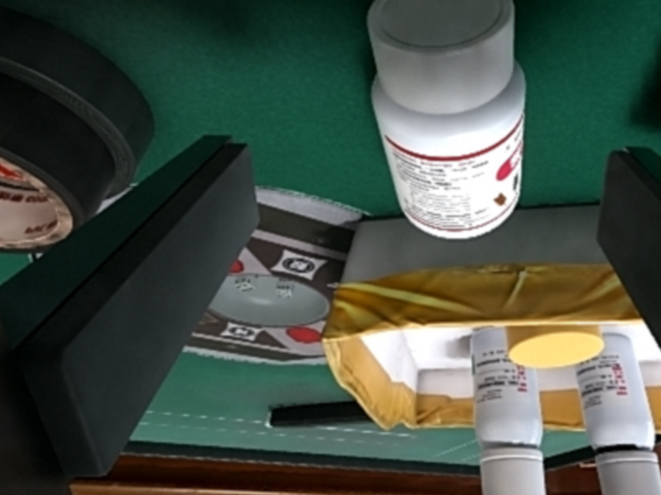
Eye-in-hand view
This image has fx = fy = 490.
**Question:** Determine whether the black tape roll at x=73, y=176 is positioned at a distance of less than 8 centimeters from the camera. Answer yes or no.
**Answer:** No.

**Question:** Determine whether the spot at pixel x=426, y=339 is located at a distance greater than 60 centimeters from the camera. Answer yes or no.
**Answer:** No.

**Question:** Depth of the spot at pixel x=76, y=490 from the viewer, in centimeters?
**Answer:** Looks like 118.4 centimeters.

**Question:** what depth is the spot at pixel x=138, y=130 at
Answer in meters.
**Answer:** Depth: 0.150 meters.

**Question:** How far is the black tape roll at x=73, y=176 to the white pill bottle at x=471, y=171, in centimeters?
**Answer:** My estimate is 9.8 centimeters.

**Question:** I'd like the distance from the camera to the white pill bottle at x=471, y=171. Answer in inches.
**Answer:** It's 4.1 inches away.

